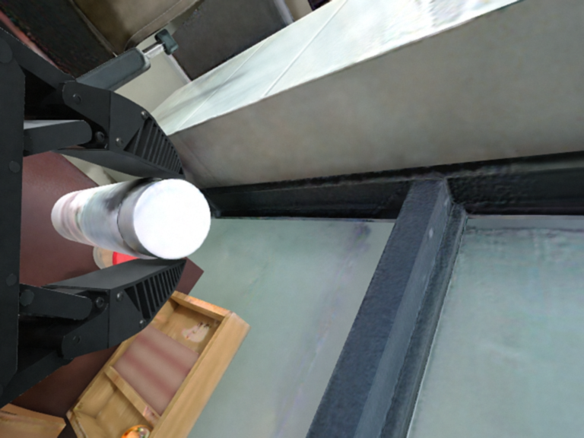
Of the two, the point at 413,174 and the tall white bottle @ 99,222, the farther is the point at 413,174.
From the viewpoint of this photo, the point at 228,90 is 27.4 inches away.
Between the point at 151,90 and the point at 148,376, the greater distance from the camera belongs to the point at 151,90.
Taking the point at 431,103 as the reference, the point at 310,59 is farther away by 5.1 inches.
